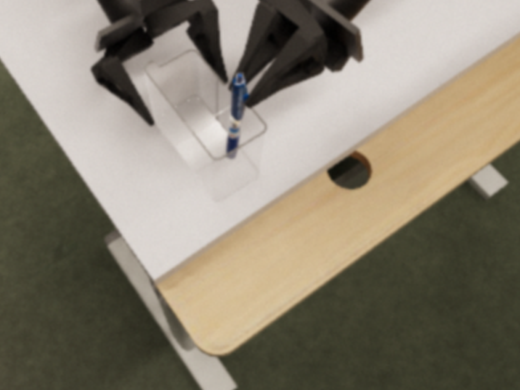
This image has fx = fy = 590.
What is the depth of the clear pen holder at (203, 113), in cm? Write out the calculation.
True size ≈ 15.2 cm
Opposite edges: (165, 62), (253, 181)
Apparent size = sqrt((253 - 165)^2 + (181 - 62)^2) = 148 px
Distance from the camera = focal length * true size / apparent size = 590 * 15.2 / 148 = 60.6 cm
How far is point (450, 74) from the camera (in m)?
0.689
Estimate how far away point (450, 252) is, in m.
1.278
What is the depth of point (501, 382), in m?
1.166
